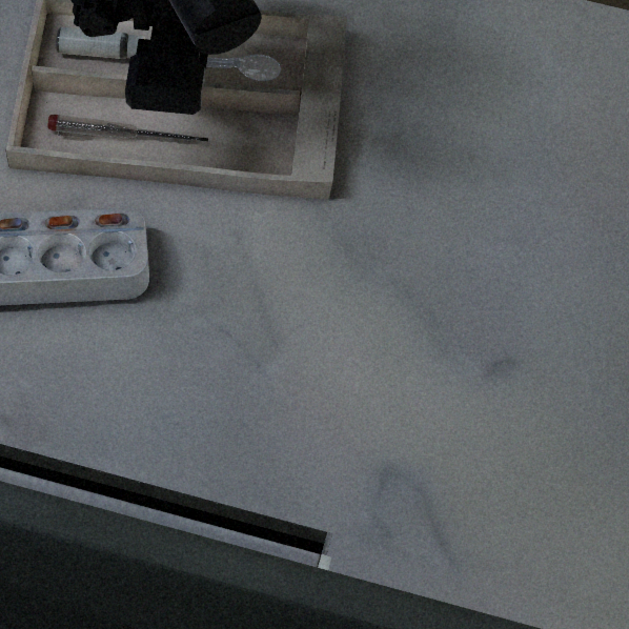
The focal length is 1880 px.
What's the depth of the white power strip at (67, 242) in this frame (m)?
1.57 m
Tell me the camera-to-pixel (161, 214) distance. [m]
1.62 m
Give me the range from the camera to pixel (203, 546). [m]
1.06 m
